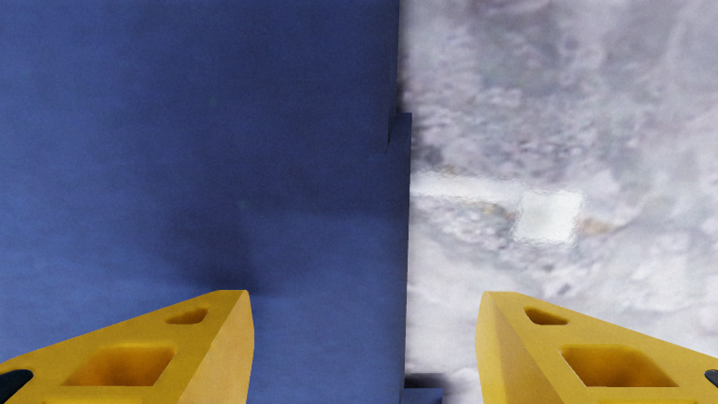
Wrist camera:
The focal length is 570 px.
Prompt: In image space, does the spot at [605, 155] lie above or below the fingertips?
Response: above

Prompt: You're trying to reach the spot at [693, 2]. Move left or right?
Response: right

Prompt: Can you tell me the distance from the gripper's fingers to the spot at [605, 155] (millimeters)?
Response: 49

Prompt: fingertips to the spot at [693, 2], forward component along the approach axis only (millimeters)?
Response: 12

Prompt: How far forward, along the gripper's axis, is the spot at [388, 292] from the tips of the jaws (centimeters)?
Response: 0.7

